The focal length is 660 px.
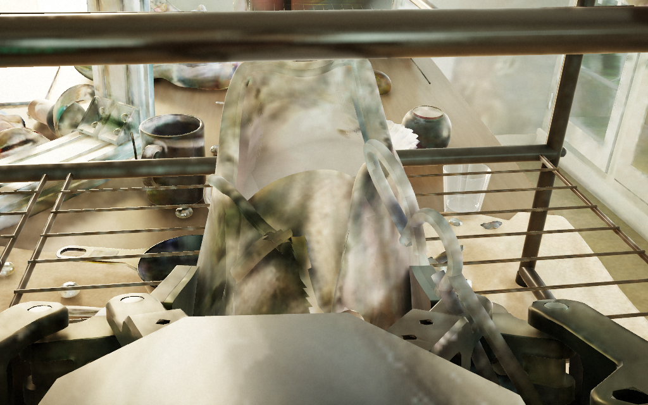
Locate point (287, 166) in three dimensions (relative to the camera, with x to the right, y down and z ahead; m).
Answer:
(-0.017, -0.016, 0.301)

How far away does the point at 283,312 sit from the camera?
0.16 m

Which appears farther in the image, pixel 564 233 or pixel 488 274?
pixel 564 233

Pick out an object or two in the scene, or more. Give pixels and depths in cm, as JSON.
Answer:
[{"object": "round container", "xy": [433, 112], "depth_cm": 87.6}, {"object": "black metal rack", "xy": [392, 35], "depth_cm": 18.9}]

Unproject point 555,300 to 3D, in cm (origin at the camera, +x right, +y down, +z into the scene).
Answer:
(5.2, 2.2, 14.8)

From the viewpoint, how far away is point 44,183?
48.1 cm

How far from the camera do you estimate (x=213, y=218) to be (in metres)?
0.19

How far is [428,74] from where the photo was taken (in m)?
1.21

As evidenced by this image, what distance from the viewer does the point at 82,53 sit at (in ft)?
0.59

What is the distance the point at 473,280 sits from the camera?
624 mm

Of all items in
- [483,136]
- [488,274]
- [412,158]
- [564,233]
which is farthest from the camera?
[483,136]

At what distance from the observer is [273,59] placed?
0.19m

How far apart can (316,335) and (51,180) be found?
48.0cm

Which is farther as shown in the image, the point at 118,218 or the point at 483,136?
the point at 483,136

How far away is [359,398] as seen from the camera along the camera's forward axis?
50mm

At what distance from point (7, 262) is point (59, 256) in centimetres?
6.9

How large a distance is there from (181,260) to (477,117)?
574 mm
